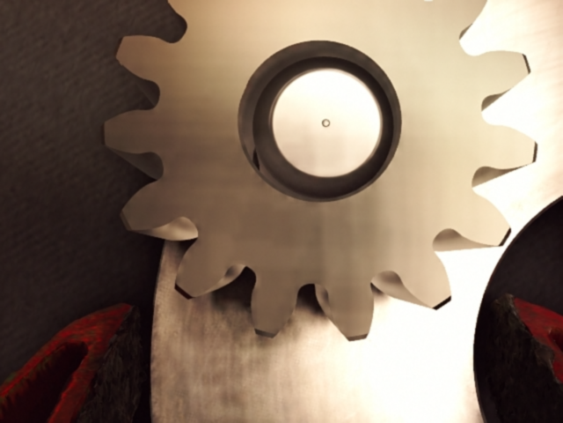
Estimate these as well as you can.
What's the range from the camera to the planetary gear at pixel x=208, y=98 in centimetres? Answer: 6.5
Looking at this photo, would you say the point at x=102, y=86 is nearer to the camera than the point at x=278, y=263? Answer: no
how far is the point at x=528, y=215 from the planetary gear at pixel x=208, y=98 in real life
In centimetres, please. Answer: 4.9
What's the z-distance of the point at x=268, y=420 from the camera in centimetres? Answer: 8.8
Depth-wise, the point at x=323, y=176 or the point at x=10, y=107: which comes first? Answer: point at x=323, y=176
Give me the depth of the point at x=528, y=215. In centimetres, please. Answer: 9.1
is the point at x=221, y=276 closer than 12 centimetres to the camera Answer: yes
